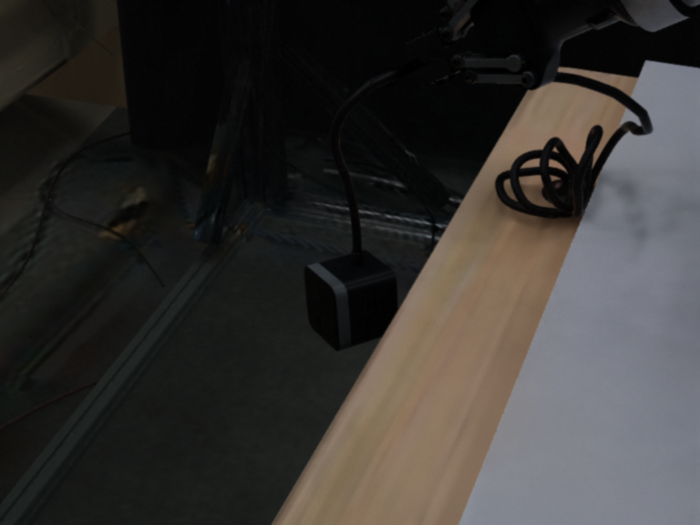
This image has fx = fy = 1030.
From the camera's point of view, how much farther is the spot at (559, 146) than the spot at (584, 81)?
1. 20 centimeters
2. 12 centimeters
2. 12 centimeters
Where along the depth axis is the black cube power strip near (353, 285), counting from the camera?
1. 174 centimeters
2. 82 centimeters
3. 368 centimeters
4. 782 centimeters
2. 82 centimeters
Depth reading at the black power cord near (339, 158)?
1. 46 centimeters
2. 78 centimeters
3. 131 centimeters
2. 78 centimeters
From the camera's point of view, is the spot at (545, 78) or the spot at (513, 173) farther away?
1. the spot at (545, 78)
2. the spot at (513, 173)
2. the spot at (513, 173)
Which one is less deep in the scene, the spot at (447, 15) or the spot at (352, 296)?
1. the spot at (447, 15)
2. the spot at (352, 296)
1. the spot at (447, 15)
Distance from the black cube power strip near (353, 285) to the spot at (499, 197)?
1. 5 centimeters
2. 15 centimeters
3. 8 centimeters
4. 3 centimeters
2. 15 centimeters
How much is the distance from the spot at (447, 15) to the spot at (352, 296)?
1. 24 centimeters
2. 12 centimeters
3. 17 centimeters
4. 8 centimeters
1. 24 centimeters
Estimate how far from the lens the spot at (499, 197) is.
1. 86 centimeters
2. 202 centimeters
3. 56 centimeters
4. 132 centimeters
1. 86 centimeters
